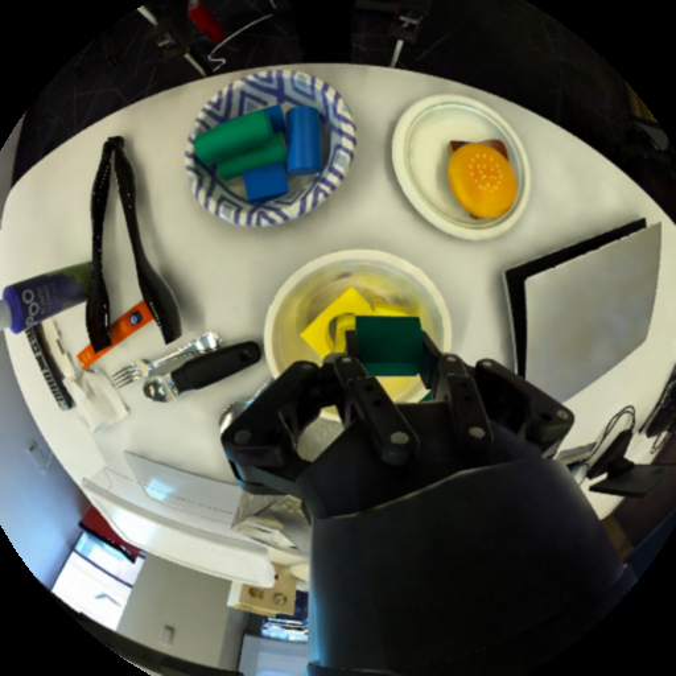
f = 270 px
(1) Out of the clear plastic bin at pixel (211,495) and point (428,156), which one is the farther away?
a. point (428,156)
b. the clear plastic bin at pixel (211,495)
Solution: b
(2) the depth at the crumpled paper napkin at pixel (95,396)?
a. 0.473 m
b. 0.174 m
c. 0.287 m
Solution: c
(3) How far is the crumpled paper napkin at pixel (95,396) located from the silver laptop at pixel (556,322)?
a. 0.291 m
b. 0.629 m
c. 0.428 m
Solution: b
